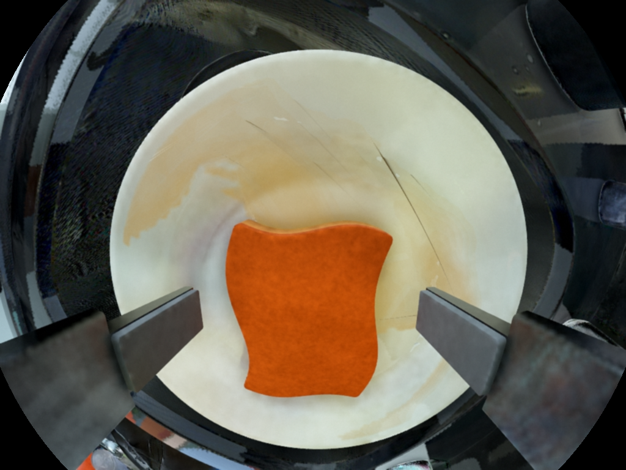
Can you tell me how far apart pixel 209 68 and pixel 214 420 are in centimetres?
25.0

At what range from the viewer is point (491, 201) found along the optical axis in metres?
0.10

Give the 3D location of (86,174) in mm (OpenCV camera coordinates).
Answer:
(-187, -50, 124)

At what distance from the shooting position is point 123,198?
0.10m

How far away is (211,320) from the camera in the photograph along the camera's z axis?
13.2cm

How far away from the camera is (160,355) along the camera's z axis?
54mm

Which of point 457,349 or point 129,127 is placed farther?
point 129,127

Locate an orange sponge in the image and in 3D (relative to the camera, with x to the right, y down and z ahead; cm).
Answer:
[325,304], at (0.6, 3.2, 10.6)

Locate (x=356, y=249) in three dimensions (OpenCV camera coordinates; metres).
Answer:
(0.019, 0.007, 0.101)

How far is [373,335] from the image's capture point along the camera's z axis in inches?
4.31

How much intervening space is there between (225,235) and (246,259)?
28 mm

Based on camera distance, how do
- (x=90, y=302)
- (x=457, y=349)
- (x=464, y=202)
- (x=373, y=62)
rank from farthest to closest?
(x=90, y=302), (x=464, y=202), (x=373, y=62), (x=457, y=349)

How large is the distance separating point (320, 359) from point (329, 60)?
14.8 centimetres

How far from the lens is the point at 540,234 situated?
0.12 meters

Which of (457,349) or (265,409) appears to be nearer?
(457,349)

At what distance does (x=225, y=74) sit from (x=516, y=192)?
0.529ft

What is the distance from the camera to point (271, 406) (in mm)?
137

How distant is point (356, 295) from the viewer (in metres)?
0.10
